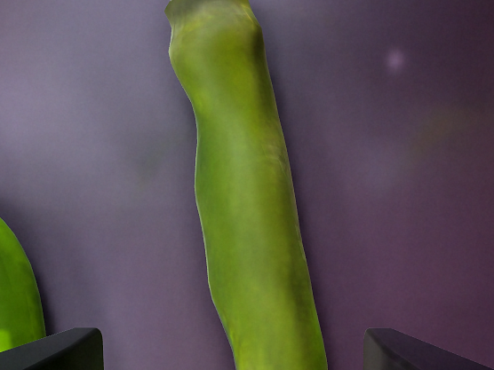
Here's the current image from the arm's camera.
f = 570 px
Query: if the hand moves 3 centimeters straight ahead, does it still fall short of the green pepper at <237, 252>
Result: Yep.
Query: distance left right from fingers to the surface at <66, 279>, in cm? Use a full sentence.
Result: The side-to-side move that centers the gripper on the surface at <66, 279> is 5.3 centimeters to the left.
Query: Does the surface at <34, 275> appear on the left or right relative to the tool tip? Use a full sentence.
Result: The surface at <34, 275> lies to the gripper's left.
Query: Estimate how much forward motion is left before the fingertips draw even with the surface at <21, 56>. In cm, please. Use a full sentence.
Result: The surface at <21, 56> lies ahead of the gripper tips, along the gripper axis, by 11.0 centimeters.
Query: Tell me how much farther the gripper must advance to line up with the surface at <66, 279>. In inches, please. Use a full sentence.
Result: Moving straight along its axis, the tool tip reaches the level of the surface at <66, 279> after 3.0 inches.
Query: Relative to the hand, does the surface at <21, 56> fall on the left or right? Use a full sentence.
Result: Horizontally, the surface at <21, 56> is offset from the gripper to the left.
